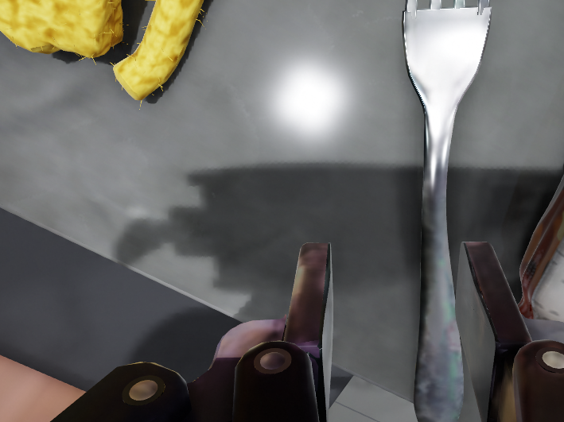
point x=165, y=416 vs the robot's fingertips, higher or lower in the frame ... Lower.
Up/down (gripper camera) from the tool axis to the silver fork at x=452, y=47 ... Up.
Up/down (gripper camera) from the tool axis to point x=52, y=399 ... Down.
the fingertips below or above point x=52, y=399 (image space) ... Above.
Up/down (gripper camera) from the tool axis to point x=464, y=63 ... Up.
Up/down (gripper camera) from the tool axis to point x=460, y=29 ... Up.
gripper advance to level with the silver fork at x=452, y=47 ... 5 cm.
